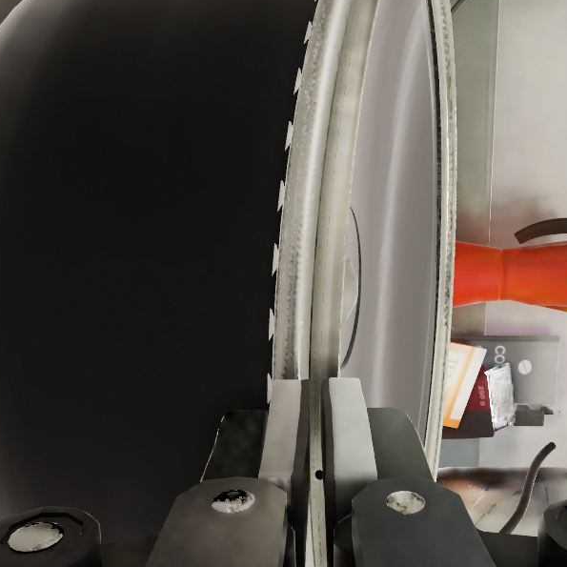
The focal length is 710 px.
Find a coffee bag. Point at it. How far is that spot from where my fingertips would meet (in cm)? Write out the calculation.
Where the fingertips would meet: pixel (314, 428), depth ≈ 12.1 cm
Coffee bag: pixel (492, 394), depth ≈ 106.7 cm
Ahead = object depth - fingertip depth = 106.7 - 12.1 = 94.6 cm
Right of the fingertips ≈ 27.9 cm
Down from the fingertips ≈ 17.0 cm
Total distance = sqrt(ahead^2 + right^2 + down^2) = sqrt(94.6^2 + 27.9^2 + 17.0^2) = 100.1 cm
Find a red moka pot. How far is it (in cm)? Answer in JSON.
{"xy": [538, 279], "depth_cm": 95.0}
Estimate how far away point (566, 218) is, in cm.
95.7
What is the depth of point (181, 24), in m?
0.153
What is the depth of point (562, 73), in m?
1.038
